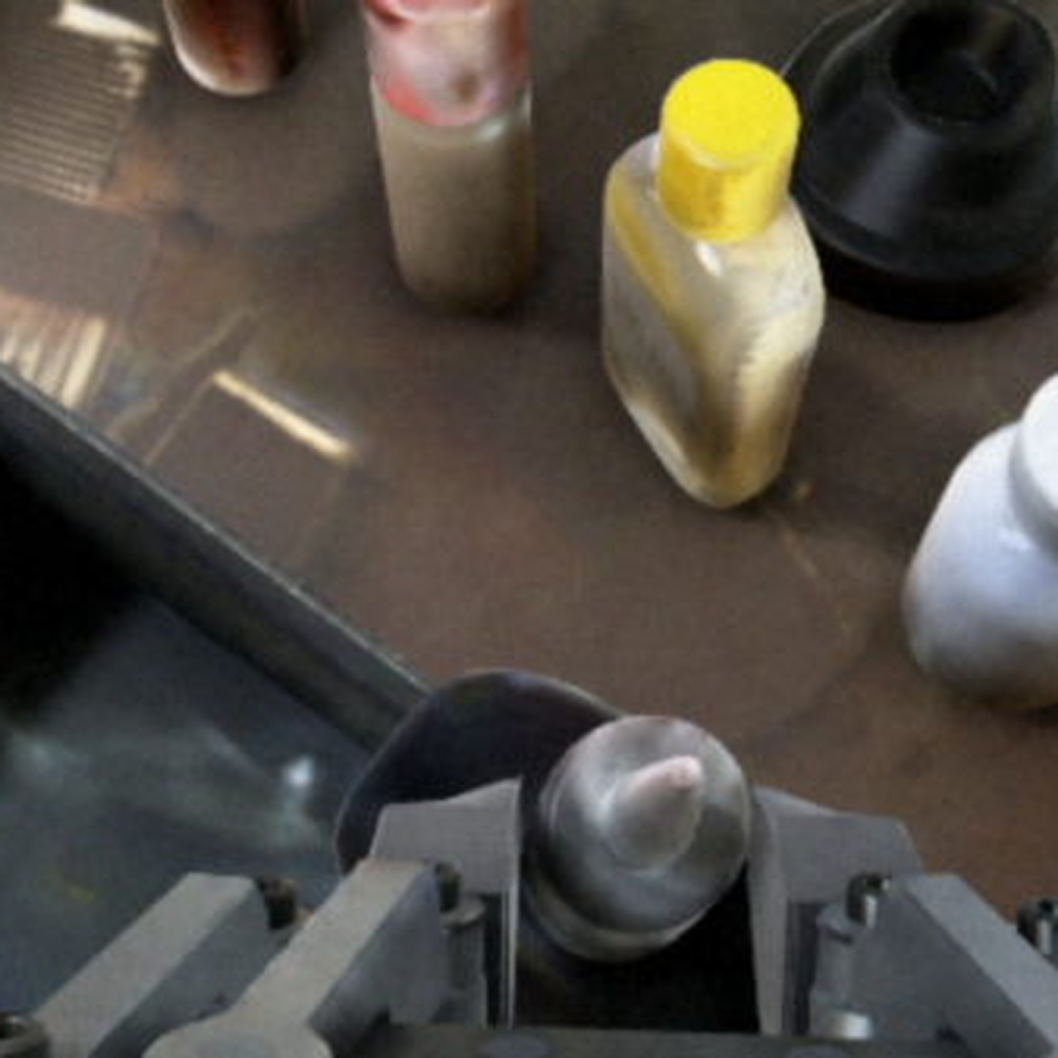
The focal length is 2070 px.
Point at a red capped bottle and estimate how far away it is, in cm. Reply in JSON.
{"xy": [472, 189], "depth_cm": 42.3}
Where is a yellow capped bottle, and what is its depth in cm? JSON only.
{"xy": [685, 306], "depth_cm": 38.2}
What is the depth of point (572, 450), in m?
0.466
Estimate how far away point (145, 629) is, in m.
0.452
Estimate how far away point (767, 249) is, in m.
0.369
